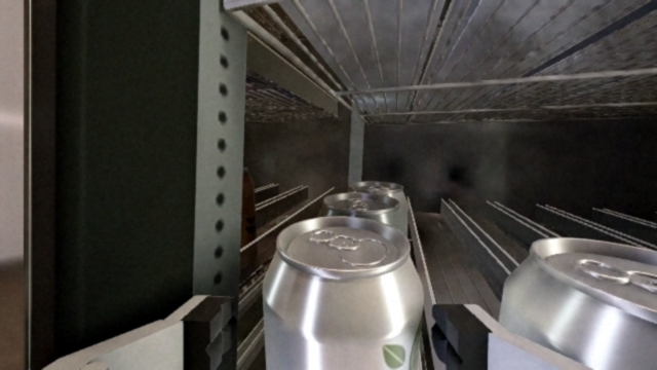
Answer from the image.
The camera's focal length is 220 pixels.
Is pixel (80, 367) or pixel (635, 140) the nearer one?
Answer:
pixel (80, 367)
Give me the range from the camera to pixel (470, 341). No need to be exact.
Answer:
about 6 centimetres
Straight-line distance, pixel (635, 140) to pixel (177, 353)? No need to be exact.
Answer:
about 85 centimetres
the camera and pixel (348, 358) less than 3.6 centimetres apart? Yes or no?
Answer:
no
